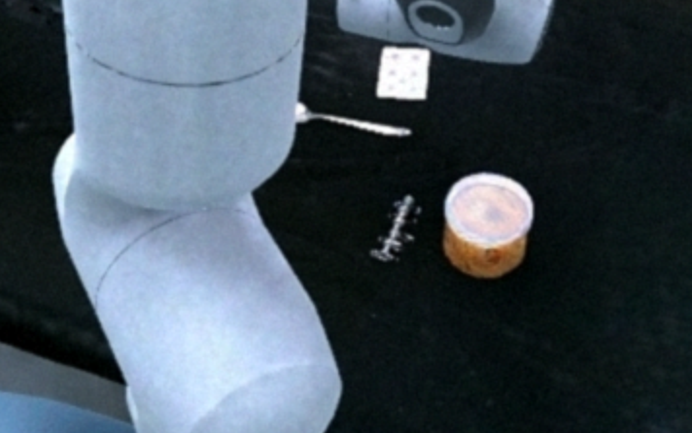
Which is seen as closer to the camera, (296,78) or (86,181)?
(296,78)

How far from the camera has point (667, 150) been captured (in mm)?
1146

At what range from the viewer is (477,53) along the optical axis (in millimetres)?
881

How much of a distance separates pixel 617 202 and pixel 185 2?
77.8 centimetres

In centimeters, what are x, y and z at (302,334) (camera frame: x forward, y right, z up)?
(54.5, -2.3, -6.1)

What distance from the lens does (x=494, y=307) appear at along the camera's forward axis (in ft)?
3.341

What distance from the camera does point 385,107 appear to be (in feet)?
3.924

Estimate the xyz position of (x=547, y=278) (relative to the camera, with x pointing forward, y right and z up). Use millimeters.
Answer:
(1039, 200, -61)

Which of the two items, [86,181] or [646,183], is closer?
[86,181]

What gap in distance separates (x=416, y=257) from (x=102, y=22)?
0.668 m

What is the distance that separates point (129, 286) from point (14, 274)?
53.9 cm

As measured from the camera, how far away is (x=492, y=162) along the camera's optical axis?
1.139 metres

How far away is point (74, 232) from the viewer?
597mm

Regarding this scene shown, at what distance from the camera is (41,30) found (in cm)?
129.5

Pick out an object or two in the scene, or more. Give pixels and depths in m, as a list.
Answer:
- round container (453,245): 1.031 m

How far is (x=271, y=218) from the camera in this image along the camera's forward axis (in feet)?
3.591

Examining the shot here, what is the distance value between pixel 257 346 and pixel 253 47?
165 mm
